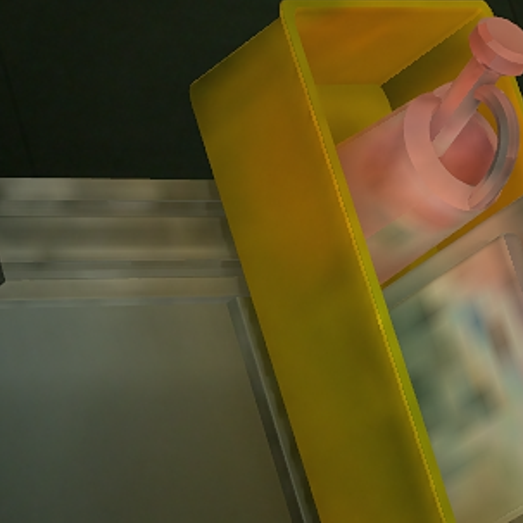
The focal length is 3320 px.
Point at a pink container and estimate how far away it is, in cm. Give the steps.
Location: (394, 170)
Edge pixels: (405, 103), (491, 203)
Size in the image = sqrt((491 - 405)**2 + (203 - 103)**2) = 132 px
Physical size ~ 6.1 cm
Distance = focal length * physical size / size in the image = 3320 * 6.1 / 132 = 153.4 cm
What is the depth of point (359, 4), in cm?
153.7
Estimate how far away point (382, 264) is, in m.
1.534
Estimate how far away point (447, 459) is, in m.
1.488
